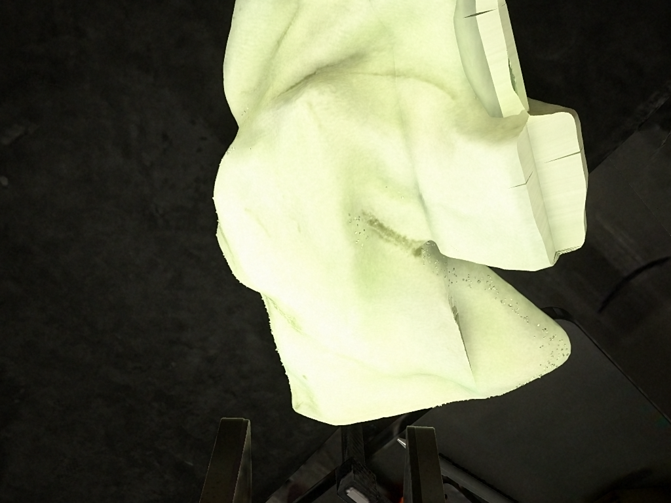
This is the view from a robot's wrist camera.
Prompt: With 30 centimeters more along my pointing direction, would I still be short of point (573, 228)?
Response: no

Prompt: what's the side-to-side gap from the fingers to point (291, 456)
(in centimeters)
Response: I'd say 2.6 centimeters left.

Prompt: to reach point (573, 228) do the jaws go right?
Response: yes

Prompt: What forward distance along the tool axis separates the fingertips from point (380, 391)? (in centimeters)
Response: Roughly 20.8 centimeters ahead of the tips.

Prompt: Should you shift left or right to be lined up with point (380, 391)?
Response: Right, no doubt.

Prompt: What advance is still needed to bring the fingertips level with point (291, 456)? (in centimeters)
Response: Approx. 22.1 centimeters.

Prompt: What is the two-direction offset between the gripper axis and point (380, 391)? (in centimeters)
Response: It's 2.7 centimeters right and 11.6 centimeters down in the gripper's frame.

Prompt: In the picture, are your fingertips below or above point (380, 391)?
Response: In the picture, the fingertips are below point (380, 391).

